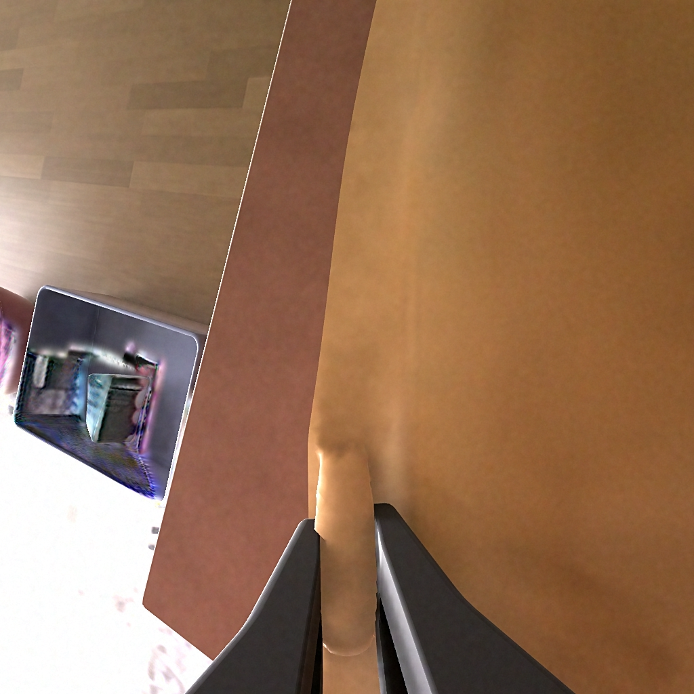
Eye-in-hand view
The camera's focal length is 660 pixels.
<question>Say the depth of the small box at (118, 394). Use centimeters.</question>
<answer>The z-distance from the camera to the small box at (118, 394) is 155.6 centimeters.</answer>
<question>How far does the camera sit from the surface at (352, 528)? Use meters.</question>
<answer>The surface at (352, 528) sits 0.100 meters from the camera.</answer>
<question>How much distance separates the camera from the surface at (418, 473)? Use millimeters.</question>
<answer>The range from the camera to the surface at (418, 473) is 108 millimeters.</answer>
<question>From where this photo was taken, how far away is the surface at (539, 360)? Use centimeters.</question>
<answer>Relative to the camera, the surface at (539, 360) sits at a depth of 9.7 centimeters.</answer>
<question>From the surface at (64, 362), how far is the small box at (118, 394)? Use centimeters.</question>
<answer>Taking depth into account, the surface at (64, 362) and the small box at (118, 394) are 27.1 centimeters apart.</answer>
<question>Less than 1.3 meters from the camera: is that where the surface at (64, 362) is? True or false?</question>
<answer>False.</answer>
